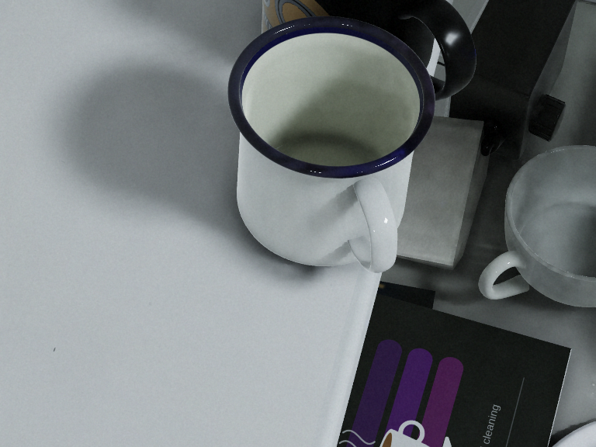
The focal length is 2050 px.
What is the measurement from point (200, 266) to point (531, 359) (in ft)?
0.91

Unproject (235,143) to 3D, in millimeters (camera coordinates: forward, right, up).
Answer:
(1002, -31, 39)

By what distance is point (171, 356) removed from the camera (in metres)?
0.93

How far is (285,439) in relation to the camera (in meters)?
0.90

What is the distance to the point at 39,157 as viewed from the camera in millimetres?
990

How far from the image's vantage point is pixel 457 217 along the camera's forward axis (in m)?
1.20

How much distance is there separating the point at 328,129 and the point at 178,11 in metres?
0.11

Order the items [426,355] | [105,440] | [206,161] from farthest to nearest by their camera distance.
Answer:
1. [426,355]
2. [206,161]
3. [105,440]

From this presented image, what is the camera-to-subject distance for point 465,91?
1.22 metres

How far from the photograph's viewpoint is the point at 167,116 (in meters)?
1.01

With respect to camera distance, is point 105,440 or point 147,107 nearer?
point 105,440

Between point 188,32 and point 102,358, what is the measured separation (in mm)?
201

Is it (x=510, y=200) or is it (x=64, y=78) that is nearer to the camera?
(x=64, y=78)

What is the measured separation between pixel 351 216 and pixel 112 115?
0.492ft

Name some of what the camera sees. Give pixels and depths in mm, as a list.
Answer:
- white mug (313,178): 903 mm

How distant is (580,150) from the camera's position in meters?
1.20

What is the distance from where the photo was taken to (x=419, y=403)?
3.732 feet

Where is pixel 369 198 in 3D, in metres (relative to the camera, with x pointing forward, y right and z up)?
(0.900, 0.031, 0.011)
